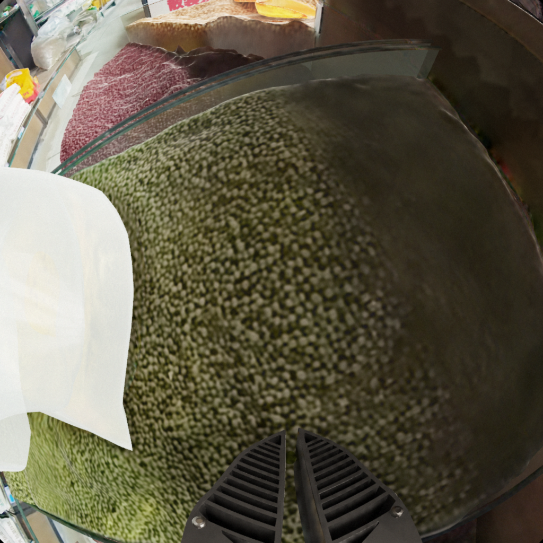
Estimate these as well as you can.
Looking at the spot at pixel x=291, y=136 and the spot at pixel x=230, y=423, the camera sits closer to the spot at pixel x=230, y=423.
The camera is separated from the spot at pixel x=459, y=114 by 15.6 centimetres.
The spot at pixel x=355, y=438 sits 9.9 centimetres from the camera.
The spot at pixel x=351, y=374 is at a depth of 11.0 centimetres.
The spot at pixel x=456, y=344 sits 10.1 centimetres from the camera.
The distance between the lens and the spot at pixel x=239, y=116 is 15.4 centimetres.
